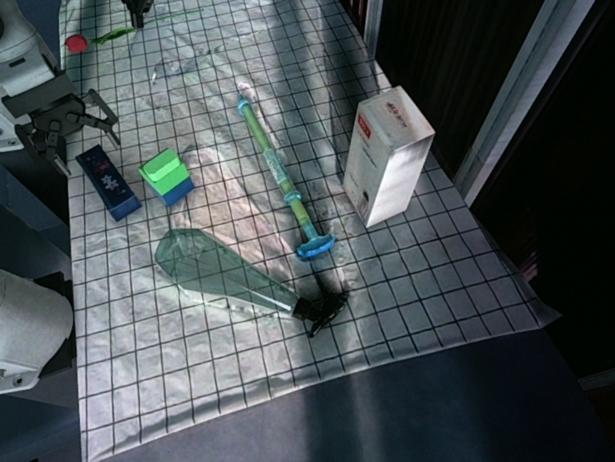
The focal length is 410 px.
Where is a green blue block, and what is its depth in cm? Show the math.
Location: (162, 173)
Edge pixels: (149, 182), (180, 160)
Apparent span = √((180 - 149)² + (182 - 160)²) = 38 px
Actual span ≈ 7.1 cm
Distance from the camera = focal length × actual span / apparent span = 410 × 7.1 / 38 = 76.6 cm
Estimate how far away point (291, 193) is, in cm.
74.4
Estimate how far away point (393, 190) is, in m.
0.657
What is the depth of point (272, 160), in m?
0.785
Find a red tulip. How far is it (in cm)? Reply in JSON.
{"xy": [71, 42], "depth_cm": 89.8}
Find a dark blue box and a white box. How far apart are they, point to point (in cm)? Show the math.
Dark blue box: pixel (118, 192), depth ≈ 74.8 cm
White box: pixel (391, 178), depth ≈ 61.7 cm
Offset in the image plane ≈ 47.1 cm
Depth offset = 74.8 - 61.7 = 13.1 cm
Total distance = √(offset in the image plane² + depth offset²) = √(47.1² + 13.1²) = 48.9 cm
